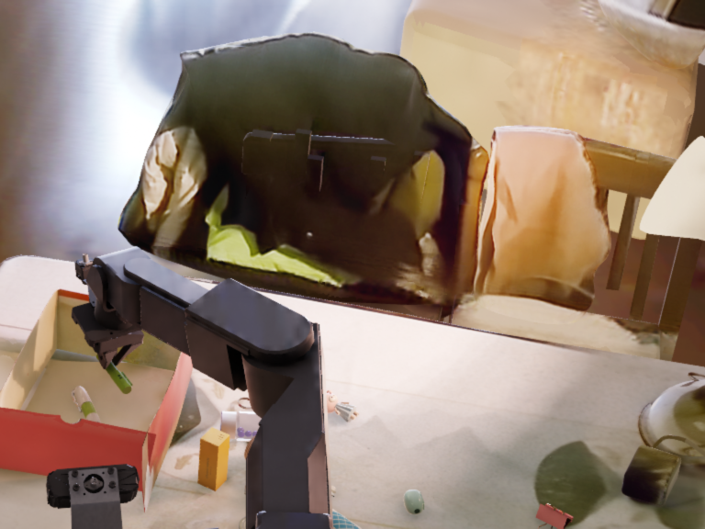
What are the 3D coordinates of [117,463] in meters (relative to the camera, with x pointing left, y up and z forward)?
(0.306, -0.259, 2.410)

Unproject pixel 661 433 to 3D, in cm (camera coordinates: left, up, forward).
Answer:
(-44.0, -24.0, 261.9)

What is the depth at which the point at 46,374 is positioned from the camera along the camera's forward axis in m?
2.612

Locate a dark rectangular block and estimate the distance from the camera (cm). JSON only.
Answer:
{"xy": [660, 475], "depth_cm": 249.4}

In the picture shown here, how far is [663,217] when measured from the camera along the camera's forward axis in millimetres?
2387

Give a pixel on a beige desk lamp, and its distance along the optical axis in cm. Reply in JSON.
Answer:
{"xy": [688, 209], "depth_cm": 237.6}

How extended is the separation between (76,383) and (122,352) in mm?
124

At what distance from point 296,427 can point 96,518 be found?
0.286 metres

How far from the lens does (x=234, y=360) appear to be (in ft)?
7.330

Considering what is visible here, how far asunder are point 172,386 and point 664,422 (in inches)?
27.84

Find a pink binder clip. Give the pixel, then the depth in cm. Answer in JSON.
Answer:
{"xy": [550, 519], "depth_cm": 244.9}

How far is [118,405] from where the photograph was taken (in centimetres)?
257.1

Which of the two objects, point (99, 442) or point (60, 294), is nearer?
point (99, 442)

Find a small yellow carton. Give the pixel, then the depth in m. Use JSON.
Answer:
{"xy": [207, 473], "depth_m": 2.439}

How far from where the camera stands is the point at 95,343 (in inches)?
96.25

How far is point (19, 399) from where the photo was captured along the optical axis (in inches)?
99.68

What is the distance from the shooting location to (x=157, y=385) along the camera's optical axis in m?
2.615

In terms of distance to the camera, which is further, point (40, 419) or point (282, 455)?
point (40, 419)

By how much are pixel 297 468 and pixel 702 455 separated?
2.559ft

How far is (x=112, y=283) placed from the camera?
7.815 ft

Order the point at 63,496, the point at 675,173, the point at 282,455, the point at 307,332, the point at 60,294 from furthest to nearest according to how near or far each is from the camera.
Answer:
the point at 60,294
the point at 675,173
the point at 307,332
the point at 282,455
the point at 63,496
